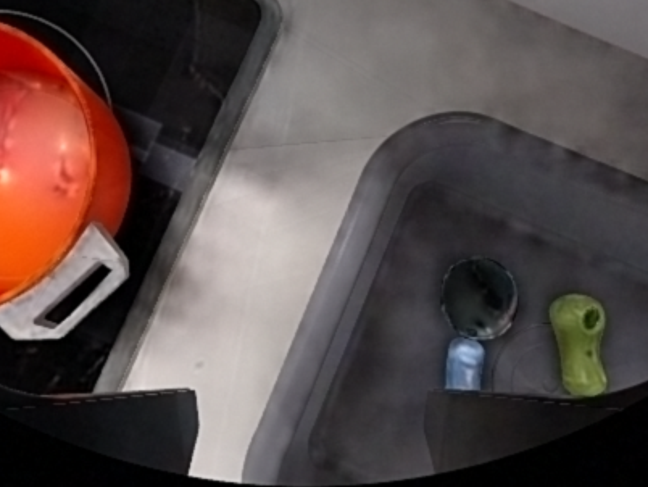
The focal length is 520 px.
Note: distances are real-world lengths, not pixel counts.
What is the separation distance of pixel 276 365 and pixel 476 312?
107 mm

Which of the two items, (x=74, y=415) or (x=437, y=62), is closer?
(x=74, y=415)

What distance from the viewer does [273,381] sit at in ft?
0.603

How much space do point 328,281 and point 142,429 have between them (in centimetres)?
10.2

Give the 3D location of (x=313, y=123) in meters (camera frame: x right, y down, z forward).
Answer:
(-0.004, -0.044, 0.185)

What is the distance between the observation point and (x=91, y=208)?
139mm

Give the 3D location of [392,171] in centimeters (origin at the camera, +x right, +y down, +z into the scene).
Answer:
(2.4, -2.6, 18.2)

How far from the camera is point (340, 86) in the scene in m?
0.186

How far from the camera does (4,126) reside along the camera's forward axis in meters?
0.172

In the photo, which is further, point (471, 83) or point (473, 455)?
point (471, 83)

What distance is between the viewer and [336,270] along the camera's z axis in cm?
18.0

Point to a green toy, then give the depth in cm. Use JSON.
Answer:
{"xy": [585, 313], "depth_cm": 23.4}

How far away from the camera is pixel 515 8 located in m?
0.191

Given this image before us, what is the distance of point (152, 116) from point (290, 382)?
0.104m

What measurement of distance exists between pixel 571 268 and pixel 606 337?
0.118 feet

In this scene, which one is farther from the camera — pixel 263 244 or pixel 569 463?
pixel 263 244

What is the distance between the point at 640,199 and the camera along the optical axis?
187mm

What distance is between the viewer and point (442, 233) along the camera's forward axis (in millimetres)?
250
